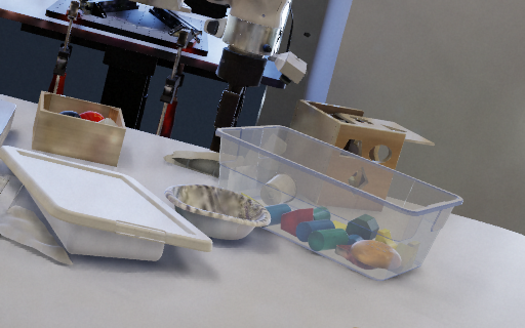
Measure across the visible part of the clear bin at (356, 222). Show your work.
Physical size ≈ 32.9 cm
Edges: (219, 158), (432, 244)
Size in the image = √((432 - 219)² + (244 - 158)²) = 230 px
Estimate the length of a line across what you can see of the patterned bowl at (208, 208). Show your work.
Physical size ≈ 13.2 cm
Edges: (165, 195), (258, 226)
Size in the image = √((258 - 165)² + (226 - 195)²) = 98 px
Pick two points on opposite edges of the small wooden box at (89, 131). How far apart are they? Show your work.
Physical size ≈ 13.7 cm
Edges: (35, 119), (123, 139)
Size in the image = √((123 - 35)² + (139 - 119)²) = 90 px
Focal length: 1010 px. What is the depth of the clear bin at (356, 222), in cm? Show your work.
Distance from the camera = focal length · physical size / size in the image = 1010 · 32.9 / 230 = 144.5 cm
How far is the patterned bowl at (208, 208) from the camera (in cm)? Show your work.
Distance from the camera = focal length · physical size / size in the image = 1010 · 13.2 / 98 = 136.0 cm
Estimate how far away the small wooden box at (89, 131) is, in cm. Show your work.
Distance from the camera = focal length · physical size / size in the image = 1010 · 13.7 / 90 = 153.7 cm
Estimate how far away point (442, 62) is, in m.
2.868
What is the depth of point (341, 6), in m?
2.969
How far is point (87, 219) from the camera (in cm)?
111.8
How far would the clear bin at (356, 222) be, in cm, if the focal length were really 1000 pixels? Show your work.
Distance from the camera = focal length · physical size / size in the image = 1000 · 32.9 / 230 = 143.0 cm
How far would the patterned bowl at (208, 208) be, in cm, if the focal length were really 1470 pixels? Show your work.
Distance from the camera = focal length · physical size / size in the image = 1470 · 13.2 / 98 = 198.0 cm
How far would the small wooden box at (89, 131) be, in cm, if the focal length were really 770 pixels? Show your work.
Distance from the camera = focal length · physical size / size in the image = 770 · 13.7 / 90 = 117.2 cm
